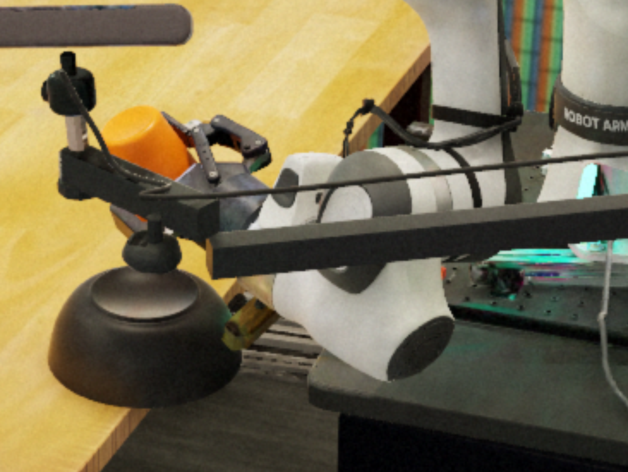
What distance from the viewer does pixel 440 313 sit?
2.109 meters

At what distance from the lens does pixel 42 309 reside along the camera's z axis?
243.9 centimetres

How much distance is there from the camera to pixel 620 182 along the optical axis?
8.116ft

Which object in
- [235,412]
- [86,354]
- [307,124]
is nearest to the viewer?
[86,354]

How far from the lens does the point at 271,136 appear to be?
2.757m

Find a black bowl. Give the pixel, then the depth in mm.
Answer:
(151, 325), 2296 mm

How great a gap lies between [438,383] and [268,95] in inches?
22.42

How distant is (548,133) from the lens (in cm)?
280.9

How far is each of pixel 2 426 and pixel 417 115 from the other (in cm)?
102.8

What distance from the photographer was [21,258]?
2.522 meters

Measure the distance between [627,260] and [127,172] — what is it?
2.189 feet

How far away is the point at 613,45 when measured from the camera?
242.5cm

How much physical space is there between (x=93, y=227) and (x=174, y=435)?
1.055m

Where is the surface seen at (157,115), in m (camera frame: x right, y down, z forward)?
(-0.133, -0.102, 2.282)

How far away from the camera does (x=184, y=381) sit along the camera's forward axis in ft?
7.540

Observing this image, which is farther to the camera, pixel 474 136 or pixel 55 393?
pixel 55 393

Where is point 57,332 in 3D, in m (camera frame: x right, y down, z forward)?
(-0.223, 0.083, 2.335)

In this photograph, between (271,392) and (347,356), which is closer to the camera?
(347,356)
